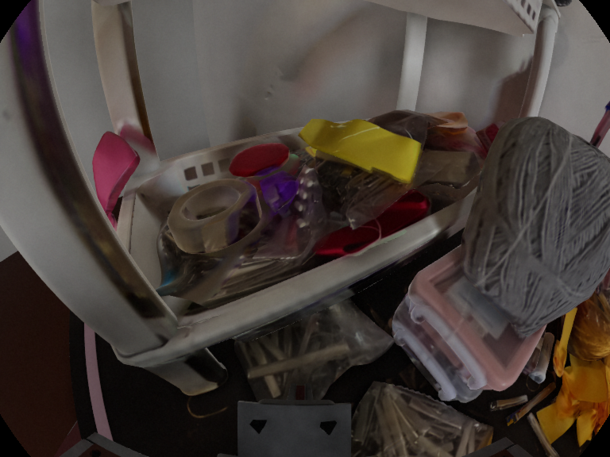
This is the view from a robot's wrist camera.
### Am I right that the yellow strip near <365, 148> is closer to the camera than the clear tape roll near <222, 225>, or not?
no

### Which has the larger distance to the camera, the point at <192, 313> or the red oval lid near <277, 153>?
the red oval lid near <277, 153>

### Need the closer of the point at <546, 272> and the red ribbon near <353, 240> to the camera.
the point at <546, 272>

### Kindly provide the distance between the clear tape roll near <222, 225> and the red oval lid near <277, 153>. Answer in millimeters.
~98 mm

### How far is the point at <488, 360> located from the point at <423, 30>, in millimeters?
~359 mm

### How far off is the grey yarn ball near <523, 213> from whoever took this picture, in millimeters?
~76 mm

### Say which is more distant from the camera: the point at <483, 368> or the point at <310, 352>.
the point at <310, 352>

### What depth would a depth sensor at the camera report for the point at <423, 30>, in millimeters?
~222 mm

